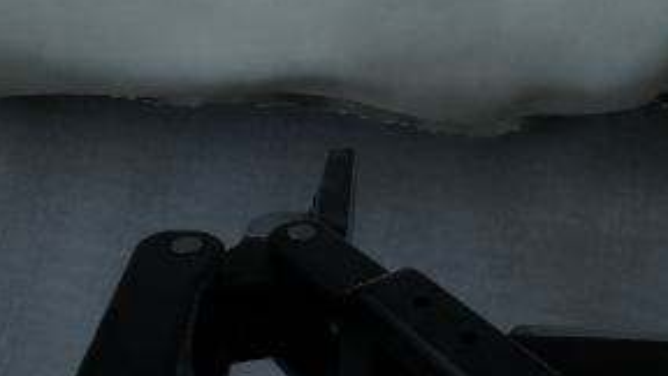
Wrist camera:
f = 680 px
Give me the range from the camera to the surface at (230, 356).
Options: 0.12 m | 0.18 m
0.12 m
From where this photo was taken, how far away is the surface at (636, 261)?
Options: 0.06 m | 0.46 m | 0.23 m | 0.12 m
0.23 m
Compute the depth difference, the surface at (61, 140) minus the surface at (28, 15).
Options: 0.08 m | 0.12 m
0.08 m
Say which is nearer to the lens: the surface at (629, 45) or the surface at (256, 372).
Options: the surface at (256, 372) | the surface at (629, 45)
the surface at (629, 45)
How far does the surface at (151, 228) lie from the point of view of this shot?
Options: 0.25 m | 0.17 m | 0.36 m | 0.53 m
0.25 m
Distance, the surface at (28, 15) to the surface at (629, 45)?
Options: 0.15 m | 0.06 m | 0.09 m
0.15 m
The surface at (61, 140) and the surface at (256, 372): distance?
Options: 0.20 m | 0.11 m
0.11 m
